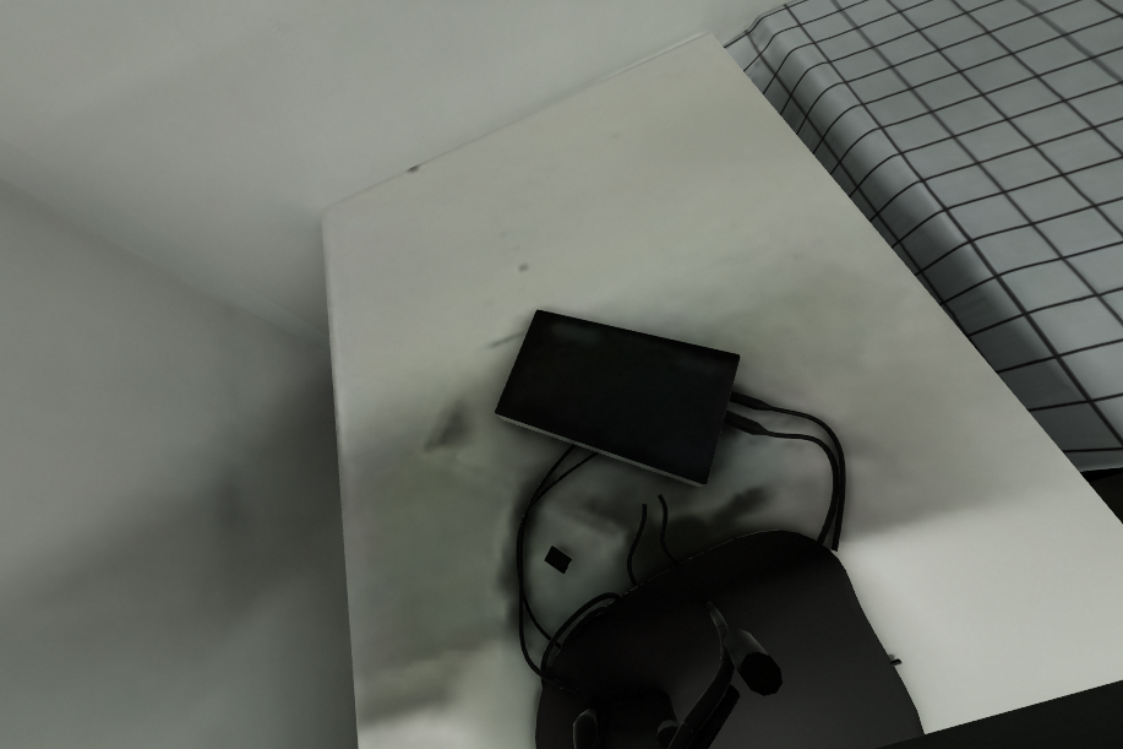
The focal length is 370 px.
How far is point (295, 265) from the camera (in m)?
0.631
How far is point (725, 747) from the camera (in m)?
0.244
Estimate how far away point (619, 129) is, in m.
0.458
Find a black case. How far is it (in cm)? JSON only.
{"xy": [577, 380], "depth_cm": 33.4}
